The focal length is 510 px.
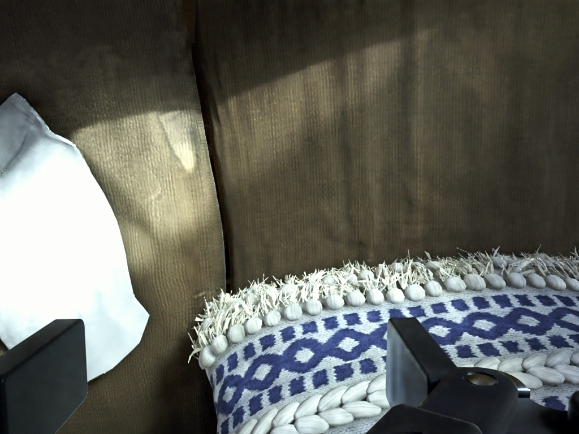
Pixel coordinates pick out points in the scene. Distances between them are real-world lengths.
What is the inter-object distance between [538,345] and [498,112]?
0.27 metres

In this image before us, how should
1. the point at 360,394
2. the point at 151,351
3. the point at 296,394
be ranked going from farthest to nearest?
1. the point at 151,351
2. the point at 296,394
3. the point at 360,394

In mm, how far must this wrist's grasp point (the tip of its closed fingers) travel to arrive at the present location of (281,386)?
342

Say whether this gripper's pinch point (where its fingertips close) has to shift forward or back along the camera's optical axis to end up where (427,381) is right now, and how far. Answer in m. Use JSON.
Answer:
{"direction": "back", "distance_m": 0.048}

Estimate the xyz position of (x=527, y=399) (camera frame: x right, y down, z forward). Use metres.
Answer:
(0.043, 0.033, 0.091)

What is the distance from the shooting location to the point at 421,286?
54.2 centimetres

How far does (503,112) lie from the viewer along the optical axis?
1.890 feet

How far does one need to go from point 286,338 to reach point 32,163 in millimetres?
348

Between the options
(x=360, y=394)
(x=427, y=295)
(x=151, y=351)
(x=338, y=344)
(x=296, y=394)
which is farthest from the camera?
(x=151, y=351)

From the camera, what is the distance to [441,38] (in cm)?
55.7

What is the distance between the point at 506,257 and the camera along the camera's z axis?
586mm

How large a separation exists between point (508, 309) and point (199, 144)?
0.38m

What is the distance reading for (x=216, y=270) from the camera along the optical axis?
2.081 feet

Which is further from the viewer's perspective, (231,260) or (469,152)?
(231,260)

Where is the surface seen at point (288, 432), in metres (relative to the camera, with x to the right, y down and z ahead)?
(-0.001, 0.174, 0.411)

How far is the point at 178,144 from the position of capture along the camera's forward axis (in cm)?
59.2

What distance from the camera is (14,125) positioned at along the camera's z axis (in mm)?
572

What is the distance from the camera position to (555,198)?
0.60m

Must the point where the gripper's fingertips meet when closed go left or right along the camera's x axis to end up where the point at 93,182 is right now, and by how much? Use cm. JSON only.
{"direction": "left", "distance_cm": 20.9}

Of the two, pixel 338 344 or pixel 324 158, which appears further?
pixel 324 158

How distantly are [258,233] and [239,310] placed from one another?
0.358ft

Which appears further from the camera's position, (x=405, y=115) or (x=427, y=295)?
(x=405, y=115)

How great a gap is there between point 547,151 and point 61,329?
58.8 cm

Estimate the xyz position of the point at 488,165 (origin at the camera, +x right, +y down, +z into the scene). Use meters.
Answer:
(0.230, -0.059, 0.589)

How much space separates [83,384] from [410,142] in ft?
1.66

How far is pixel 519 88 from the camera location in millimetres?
569

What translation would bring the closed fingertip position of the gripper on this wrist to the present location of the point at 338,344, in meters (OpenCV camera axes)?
(0.060, 0.087, 0.340)
